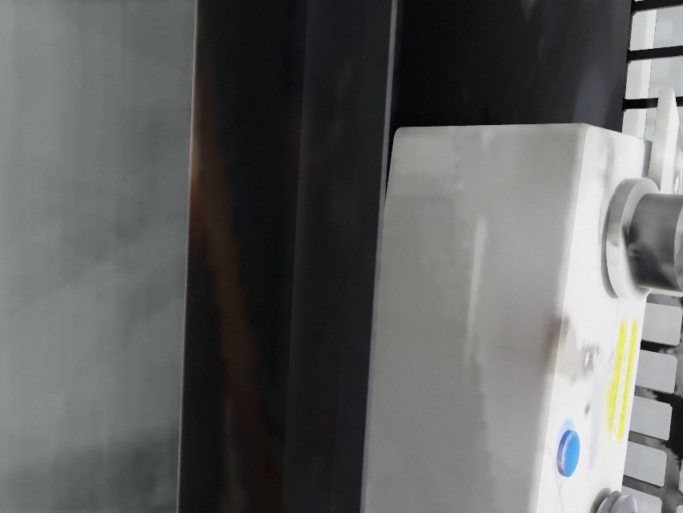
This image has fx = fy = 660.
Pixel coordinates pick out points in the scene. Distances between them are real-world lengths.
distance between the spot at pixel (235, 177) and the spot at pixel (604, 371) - 151 mm
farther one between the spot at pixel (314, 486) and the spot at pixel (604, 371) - The spot at pixel (604, 371)
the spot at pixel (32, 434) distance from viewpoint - 146 mm
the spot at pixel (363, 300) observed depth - 65 mm
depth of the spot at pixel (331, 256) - 61 mm
